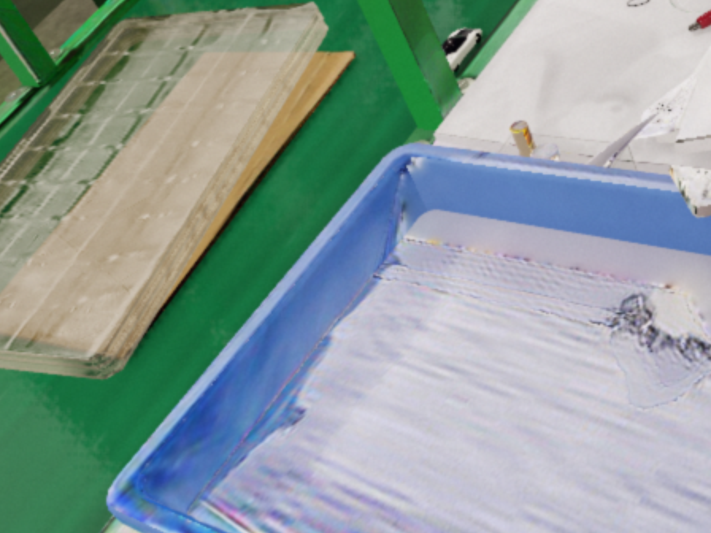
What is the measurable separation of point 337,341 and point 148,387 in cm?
22.3

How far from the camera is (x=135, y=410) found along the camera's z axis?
1.055 m

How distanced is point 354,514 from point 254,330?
16.9 cm

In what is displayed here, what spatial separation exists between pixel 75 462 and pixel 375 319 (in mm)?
300

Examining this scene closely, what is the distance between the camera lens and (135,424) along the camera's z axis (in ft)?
3.416

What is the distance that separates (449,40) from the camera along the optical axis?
1.230m

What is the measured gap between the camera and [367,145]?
1.195m

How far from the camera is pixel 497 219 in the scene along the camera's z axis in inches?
37.43

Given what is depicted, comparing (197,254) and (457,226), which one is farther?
(197,254)

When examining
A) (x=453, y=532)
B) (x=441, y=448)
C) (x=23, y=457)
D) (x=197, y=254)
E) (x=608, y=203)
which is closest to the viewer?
(x=453, y=532)

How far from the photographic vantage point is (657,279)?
837mm

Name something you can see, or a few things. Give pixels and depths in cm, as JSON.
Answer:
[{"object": "brown board", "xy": [300, 105], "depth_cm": 128.3}, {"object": "clear plastic tray", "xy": [5, 268], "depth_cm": 122.6}]

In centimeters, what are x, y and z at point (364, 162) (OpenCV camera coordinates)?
(0.9, -9.9, 117.6)

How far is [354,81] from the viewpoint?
50.63 inches

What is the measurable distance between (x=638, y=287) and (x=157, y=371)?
44.5 cm

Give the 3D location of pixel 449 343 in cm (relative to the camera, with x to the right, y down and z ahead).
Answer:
(6.8, 5.5, 87.6)

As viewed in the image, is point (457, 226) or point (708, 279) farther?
point (457, 226)

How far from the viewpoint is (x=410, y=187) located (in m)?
0.983
